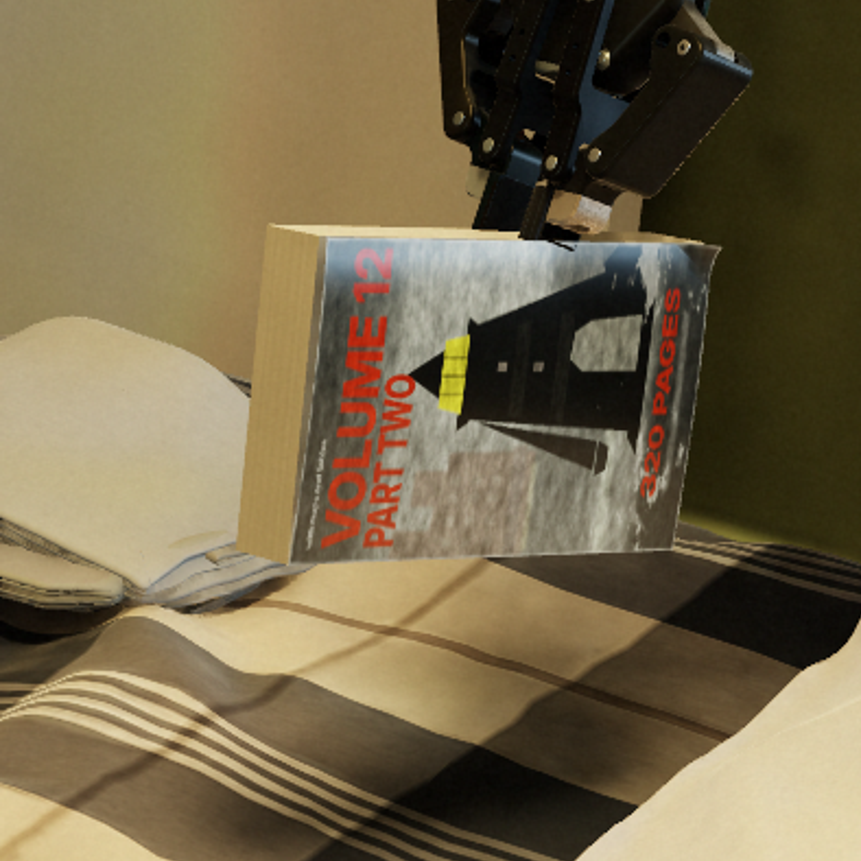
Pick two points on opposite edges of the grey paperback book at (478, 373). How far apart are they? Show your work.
True size ≈ 10.9 cm
Endpoints: (475, 556), (481, 231)
Size in pixels = √((481 − 475)² + (556 − 231)²) = 325 px
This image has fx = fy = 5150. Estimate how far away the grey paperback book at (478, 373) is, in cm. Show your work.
Distance = focal length × true size / size in pixels = 5150 × 10.9 / 325 = 172.7 cm
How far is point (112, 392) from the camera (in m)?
2.046
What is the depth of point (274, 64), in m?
3.631
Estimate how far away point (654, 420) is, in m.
1.742
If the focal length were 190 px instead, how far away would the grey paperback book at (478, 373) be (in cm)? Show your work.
Distance = focal length × true size / size in pixels = 190 × 10.9 / 325 = 6.4 cm
